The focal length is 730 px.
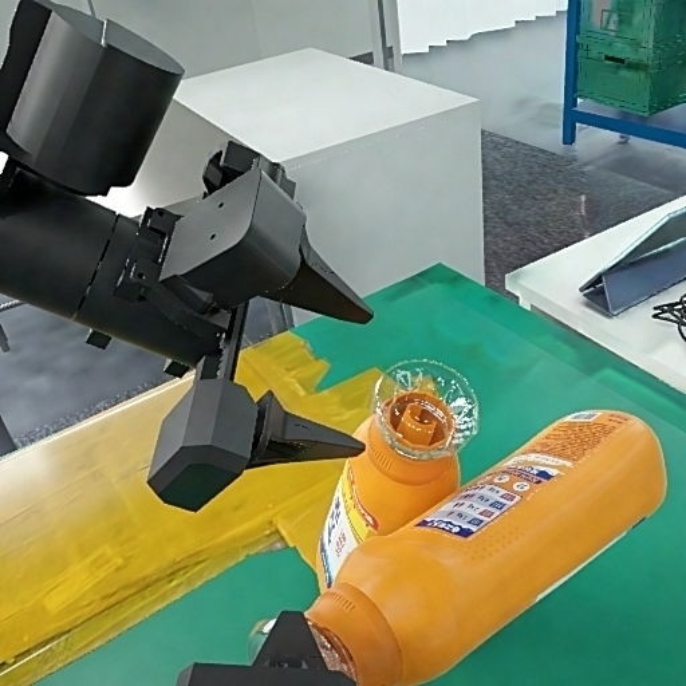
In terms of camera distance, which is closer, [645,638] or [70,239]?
[70,239]

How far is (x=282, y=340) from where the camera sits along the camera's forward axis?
1.01 metres

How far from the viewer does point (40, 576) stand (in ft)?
2.34

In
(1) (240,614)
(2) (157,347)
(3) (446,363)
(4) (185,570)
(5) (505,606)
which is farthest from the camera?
(3) (446,363)

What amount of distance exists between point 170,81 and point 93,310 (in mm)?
107

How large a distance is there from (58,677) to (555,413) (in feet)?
1.82

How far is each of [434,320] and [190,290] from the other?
70.7 cm

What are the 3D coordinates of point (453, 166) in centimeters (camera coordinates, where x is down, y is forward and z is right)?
(-45.3, 188.4, 28.4)

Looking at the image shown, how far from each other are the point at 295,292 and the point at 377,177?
1.42m

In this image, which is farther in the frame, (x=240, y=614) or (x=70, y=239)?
(x=240, y=614)

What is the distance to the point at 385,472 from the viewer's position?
1.464 ft

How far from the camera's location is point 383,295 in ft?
3.53

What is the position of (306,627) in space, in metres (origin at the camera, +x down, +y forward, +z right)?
(0.127, 0.328, -0.016)

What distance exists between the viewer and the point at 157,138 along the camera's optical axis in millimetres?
1796

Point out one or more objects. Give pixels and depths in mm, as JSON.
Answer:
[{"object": "orange bottle", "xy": [391, 610], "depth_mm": 354}, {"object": "tablet", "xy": [654, 276], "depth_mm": 1016}]

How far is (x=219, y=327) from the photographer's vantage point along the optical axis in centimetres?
33.6

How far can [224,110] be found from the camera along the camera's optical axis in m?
2.05

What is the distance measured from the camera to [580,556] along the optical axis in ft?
1.37
